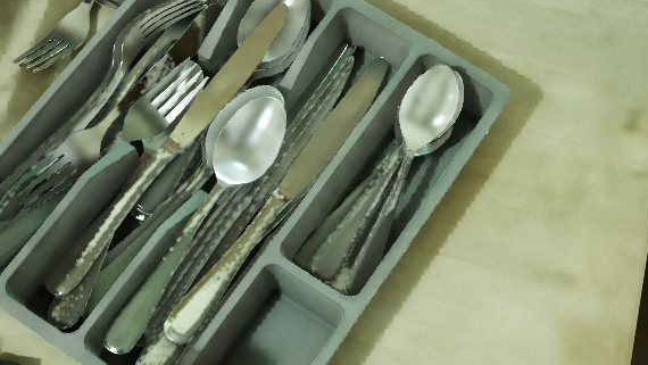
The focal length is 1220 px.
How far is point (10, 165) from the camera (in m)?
0.801
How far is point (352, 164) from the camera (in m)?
0.814
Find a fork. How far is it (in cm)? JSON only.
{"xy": [71, 122], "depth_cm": 81.9}
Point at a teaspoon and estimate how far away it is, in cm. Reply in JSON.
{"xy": [437, 96], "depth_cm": 81.0}
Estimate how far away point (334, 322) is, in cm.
78.2
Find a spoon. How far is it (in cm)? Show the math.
Position in the image: (257, 129)
Edge pixels: (122, 354), (276, 97)
Apparent size = √((276 - 122)² + (354 - 97)²) = 300 px
Real size ≈ 19.5 cm
Distance = focal length × real size / apparent size = 1220 × 19.5 / 300 = 79.3 cm
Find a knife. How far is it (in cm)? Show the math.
Position in the image: (204, 110)
Edge pixels: (50, 292), (288, 6)
Apparent size = √((288 - 50)² + (292 - 6)²) = 372 px
Real size ≈ 25.0 cm
Distance = focal length × real size / apparent size = 1220 × 25.0 / 372 = 82.0 cm
